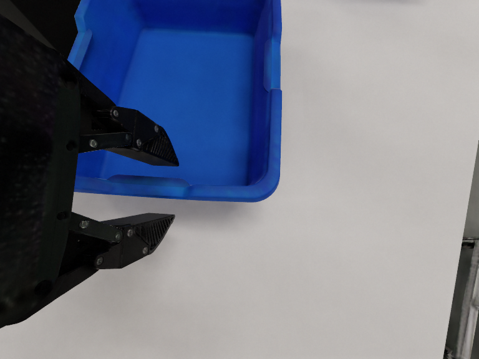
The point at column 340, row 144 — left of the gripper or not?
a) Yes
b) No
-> b)
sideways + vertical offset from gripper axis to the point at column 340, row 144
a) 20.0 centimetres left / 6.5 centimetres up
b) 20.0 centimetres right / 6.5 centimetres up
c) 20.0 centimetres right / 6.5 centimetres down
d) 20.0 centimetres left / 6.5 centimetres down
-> b)
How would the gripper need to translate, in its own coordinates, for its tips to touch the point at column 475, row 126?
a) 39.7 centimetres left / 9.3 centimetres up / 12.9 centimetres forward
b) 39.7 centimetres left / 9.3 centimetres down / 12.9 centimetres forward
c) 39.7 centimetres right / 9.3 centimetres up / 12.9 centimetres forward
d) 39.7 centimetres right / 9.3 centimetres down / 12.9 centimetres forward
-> c)
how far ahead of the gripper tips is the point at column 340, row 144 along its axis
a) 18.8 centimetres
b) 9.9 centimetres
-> b)
